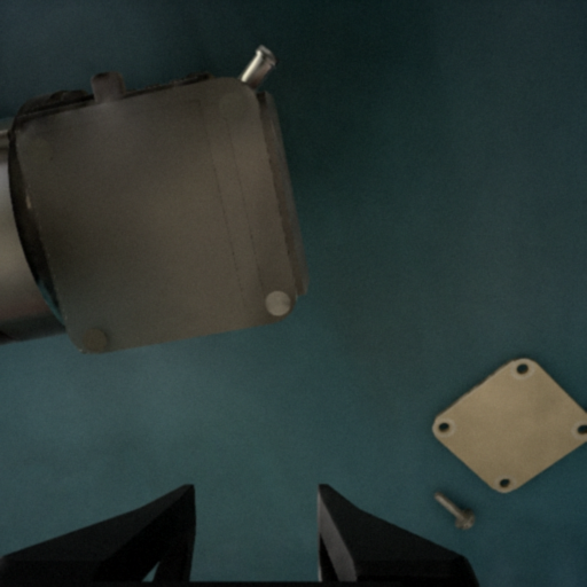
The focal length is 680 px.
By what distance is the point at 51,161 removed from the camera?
0.186 m

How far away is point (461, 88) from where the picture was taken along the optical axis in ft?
1.012

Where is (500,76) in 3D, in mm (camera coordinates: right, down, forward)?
(93, -98, 306)

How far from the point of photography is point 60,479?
0.410 metres

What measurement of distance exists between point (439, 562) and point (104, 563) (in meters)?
0.053

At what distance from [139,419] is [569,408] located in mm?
241

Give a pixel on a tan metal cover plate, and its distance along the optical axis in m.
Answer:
(507, 441), 0.383 m

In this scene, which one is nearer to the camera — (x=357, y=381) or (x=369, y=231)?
(x=369, y=231)

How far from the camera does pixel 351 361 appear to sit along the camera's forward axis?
1.211 ft

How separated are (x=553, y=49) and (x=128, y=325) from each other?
0.743 ft

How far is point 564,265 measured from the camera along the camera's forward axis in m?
0.342

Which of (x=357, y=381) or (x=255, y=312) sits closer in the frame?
(x=255, y=312)

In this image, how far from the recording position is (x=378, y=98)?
31.2 centimetres

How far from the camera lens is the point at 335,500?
0.158 metres

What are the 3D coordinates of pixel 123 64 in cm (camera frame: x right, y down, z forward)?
(-7.8, -10.4, 31.0)

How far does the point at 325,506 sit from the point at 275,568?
308 millimetres

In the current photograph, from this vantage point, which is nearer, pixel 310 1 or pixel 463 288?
pixel 310 1

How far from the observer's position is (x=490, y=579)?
431 millimetres
